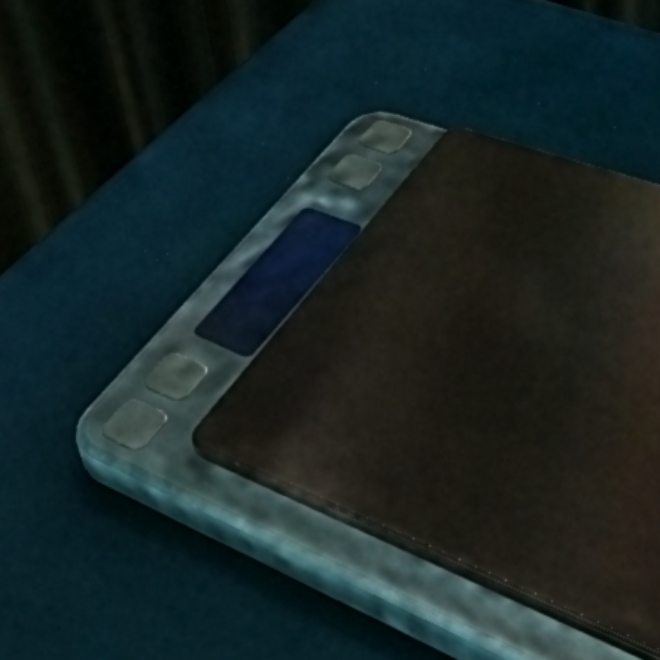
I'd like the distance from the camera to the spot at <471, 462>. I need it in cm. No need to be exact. 23 centimetres
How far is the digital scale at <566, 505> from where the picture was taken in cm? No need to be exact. 22 centimetres
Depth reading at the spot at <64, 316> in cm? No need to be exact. 28 centimetres
